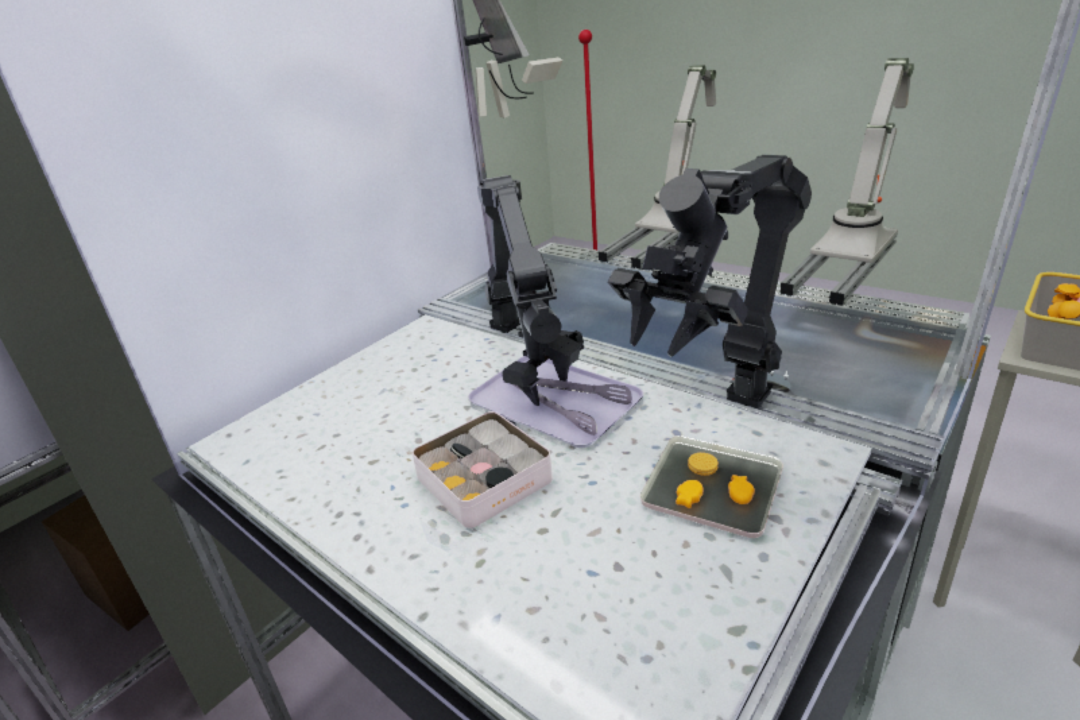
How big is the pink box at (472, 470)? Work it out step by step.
True span ≈ 19.4 cm
Edges: (433, 494), (530, 437)
Apparent span = sqrt((530 - 433)^2 + (494 - 437)^2) = 113 px
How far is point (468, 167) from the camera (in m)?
1.794
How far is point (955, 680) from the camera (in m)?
1.611
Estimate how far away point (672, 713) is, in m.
0.709
